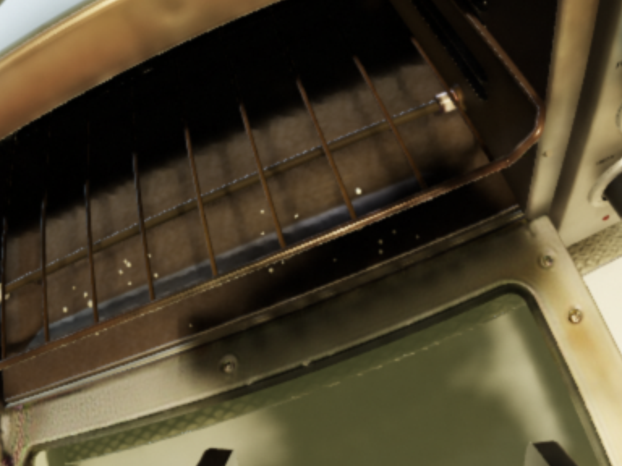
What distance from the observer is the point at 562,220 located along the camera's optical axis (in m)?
0.225

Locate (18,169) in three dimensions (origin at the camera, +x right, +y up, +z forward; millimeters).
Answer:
(-230, 47, 358)

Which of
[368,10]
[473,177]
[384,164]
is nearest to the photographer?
[473,177]

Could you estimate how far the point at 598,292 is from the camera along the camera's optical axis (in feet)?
0.905

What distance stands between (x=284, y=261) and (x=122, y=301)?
101 mm

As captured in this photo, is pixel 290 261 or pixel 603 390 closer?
pixel 603 390

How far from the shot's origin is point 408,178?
0.269m

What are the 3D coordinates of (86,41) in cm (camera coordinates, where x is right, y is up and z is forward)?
(-4.7, 3.9, 9.5)

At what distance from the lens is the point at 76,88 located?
4.12 inches

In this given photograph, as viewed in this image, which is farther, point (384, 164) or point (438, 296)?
point (384, 164)

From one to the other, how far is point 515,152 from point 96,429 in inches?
9.71

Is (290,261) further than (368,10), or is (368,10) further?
(368,10)

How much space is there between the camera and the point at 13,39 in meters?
0.094

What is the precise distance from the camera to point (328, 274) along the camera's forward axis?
252mm

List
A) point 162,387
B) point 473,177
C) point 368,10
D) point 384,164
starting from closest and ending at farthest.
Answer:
point 473,177
point 162,387
point 384,164
point 368,10

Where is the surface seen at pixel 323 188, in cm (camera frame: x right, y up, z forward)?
(0.7, 2.4, 28.1)

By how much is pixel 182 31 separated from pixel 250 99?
9.05 inches

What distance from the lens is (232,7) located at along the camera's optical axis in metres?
0.099

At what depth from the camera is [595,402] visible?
0.638ft

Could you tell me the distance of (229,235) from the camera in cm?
28.4

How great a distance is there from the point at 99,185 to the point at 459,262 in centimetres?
23.9

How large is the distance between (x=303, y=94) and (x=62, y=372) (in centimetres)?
20.7

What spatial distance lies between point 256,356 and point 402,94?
0.555 feet
